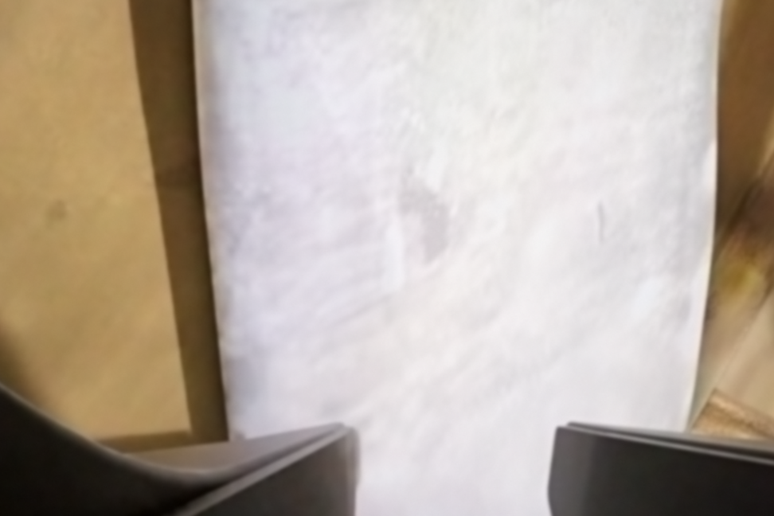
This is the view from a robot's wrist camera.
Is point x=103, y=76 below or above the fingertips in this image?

Above.

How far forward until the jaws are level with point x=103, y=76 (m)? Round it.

0.02 m.

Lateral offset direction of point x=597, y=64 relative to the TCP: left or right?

Right.

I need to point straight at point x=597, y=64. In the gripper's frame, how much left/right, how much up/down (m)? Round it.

Right by 0.03 m, up by 0.02 m.

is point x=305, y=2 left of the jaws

Yes.

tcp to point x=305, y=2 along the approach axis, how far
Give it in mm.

15 mm.

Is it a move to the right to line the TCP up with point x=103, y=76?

No.

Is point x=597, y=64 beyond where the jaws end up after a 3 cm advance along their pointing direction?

Yes.

